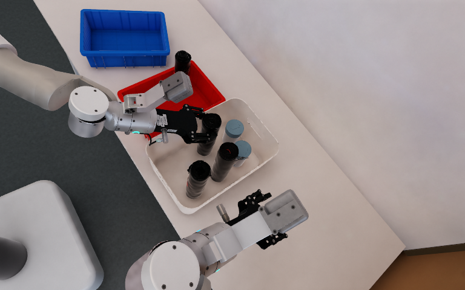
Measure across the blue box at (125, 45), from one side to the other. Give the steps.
Actual size ≈ 18.1 cm
Edge pixels: (125, 10), (125, 67)
Size in pixels = 67 - 10 = 57 px
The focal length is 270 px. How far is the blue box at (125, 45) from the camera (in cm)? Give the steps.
Depth = focal length * actual size / size in pixels = 270 * 18.1 / 57 = 85.7 cm
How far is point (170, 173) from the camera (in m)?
0.722
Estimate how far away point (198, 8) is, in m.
1.025
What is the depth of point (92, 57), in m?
0.769
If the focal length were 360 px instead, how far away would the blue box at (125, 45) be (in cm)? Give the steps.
Depth = focal length * actual size / size in pixels = 360 * 18.1 / 57 = 114.3 cm
